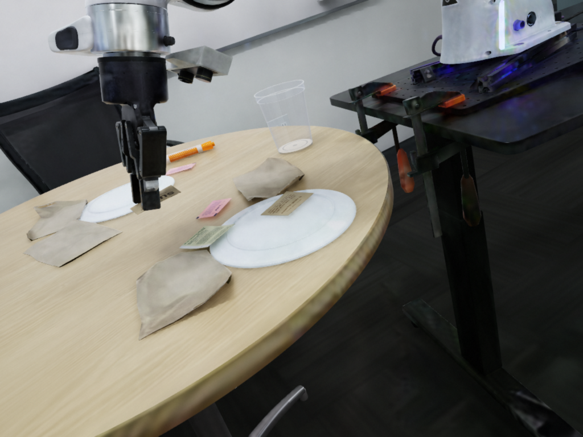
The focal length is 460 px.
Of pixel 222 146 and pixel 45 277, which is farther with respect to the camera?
pixel 222 146

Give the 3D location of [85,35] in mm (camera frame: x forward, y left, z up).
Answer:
(502, 224, 199)

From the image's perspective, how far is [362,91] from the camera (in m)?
0.90

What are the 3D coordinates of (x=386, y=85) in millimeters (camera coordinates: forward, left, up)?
(925, -190, 266)

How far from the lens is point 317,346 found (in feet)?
4.76

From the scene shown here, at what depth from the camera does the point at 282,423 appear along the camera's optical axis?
1226 millimetres

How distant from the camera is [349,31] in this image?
2.21m

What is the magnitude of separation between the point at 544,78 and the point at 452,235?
34.4 cm

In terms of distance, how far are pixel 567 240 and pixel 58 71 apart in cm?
186.8

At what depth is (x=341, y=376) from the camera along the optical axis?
4.300 ft

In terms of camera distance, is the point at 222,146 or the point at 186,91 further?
the point at 186,91

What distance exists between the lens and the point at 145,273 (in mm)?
555

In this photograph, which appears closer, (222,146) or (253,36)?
(222,146)

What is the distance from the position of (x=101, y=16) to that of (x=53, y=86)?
1372mm

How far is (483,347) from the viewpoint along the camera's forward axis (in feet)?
3.41

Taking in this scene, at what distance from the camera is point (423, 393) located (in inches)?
46.59

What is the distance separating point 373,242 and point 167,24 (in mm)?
339
